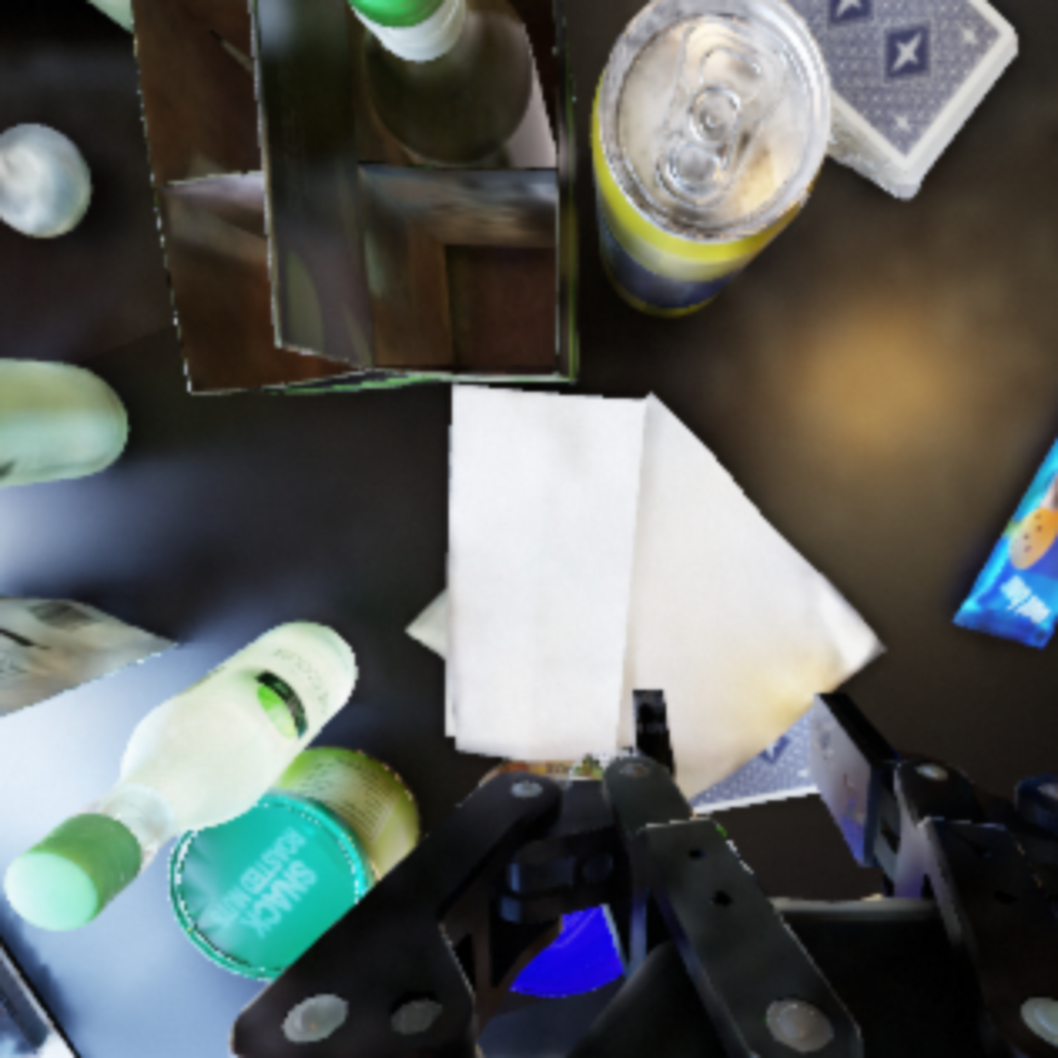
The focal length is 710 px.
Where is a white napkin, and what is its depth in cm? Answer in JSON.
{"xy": [540, 634], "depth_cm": 33.1}
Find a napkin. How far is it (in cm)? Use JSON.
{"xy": [694, 621], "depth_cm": 34.2}
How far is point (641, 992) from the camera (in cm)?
8.0
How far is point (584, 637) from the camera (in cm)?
33.5
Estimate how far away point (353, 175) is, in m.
0.190
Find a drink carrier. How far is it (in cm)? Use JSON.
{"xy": [252, 262], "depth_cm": 24.9}
